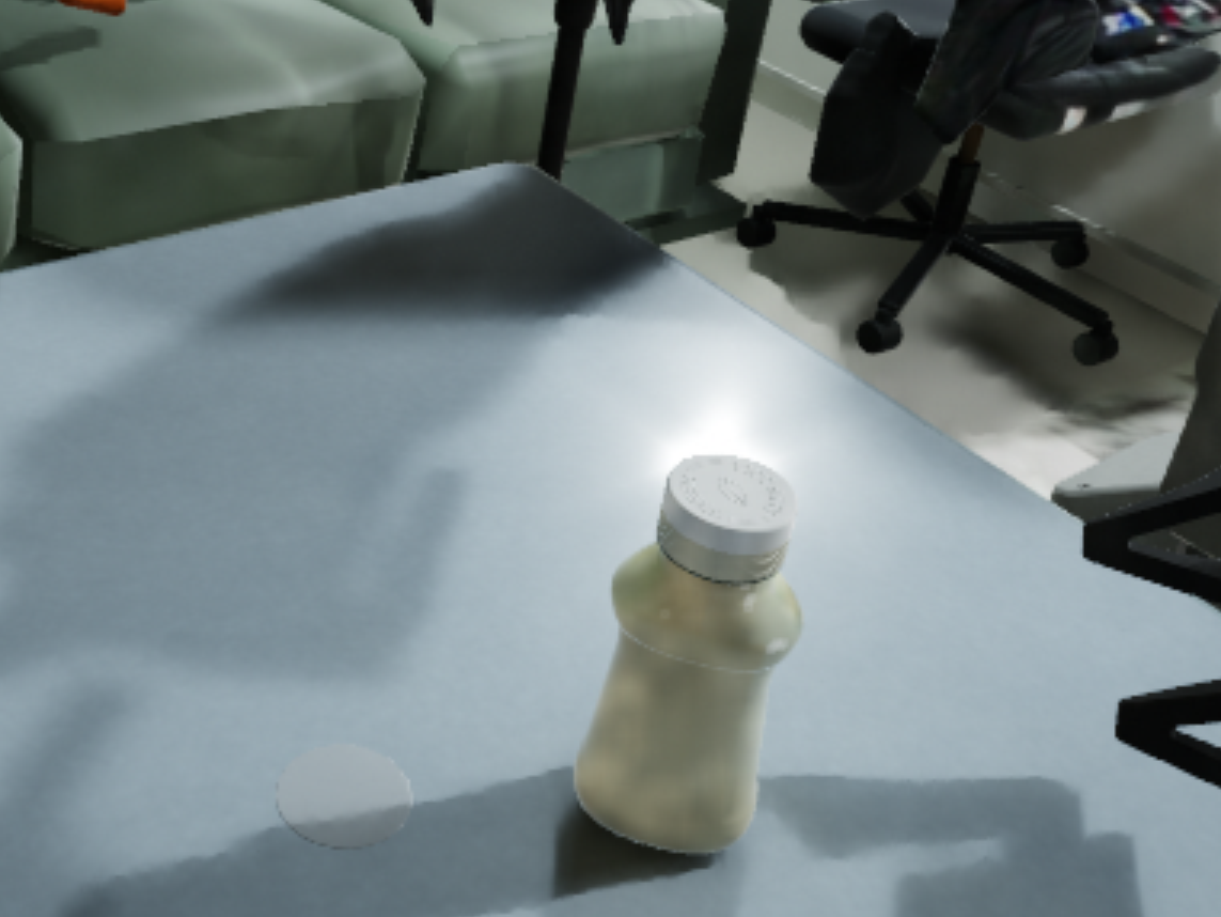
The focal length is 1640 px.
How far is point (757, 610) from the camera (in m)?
0.500
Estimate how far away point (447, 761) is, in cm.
57.7
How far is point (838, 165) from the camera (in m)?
2.427
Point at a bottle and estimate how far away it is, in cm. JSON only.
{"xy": [652, 777], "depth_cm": 53.5}
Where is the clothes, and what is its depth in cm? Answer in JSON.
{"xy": [1180, 14], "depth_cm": 225.0}
